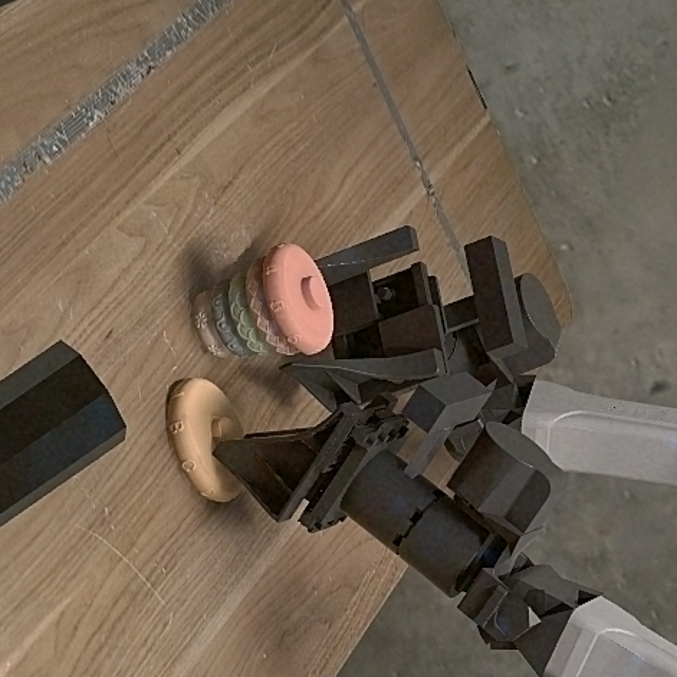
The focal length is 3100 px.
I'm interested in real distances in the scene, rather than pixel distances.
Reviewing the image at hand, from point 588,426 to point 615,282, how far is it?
2.018ft

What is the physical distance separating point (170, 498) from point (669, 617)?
42.74 inches

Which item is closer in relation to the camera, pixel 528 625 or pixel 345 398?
pixel 528 625

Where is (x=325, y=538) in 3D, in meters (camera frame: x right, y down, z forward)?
(-0.010, 0.157, 2.429)

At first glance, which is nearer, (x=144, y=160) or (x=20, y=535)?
(x=20, y=535)

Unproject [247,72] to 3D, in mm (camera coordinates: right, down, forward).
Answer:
(-75, -221, 2569)

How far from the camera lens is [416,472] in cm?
221.2

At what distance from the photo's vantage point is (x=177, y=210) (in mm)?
2376

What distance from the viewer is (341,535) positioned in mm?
2456

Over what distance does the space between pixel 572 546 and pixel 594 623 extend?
1.049 metres

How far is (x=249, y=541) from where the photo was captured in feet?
7.589

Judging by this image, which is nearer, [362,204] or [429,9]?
[362,204]

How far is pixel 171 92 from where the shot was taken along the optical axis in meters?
2.430

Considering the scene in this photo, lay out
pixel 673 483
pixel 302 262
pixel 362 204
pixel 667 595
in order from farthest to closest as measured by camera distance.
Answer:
pixel 667 595, pixel 362 204, pixel 673 483, pixel 302 262

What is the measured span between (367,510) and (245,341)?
186mm

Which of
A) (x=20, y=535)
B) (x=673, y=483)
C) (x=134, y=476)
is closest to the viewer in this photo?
(x=20, y=535)

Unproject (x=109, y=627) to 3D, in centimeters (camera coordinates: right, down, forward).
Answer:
(-15.5, 19.6, 209.3)

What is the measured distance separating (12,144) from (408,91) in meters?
0.761

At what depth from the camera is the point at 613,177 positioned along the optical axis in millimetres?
3042

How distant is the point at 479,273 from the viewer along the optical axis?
241.3 centimetres

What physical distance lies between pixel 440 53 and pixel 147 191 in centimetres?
69.9

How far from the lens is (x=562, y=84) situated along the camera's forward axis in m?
3.024

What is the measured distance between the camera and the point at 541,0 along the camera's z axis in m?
3.000
